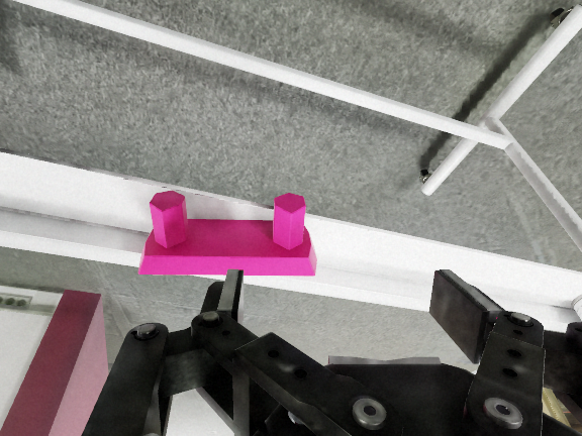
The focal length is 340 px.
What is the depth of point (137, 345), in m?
0.096
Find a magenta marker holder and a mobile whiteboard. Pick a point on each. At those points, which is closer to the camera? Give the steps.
Magenta marker holder: at (169, 245), depth ≈ 27.0 cm
Mobile whiteboard: at (340, 256), depth ≈ 36.0 cm
Comparison: 27.0 < 36.0
Closer to the camera: magenta marker holder
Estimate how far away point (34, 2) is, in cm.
57.4
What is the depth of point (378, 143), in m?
1.053
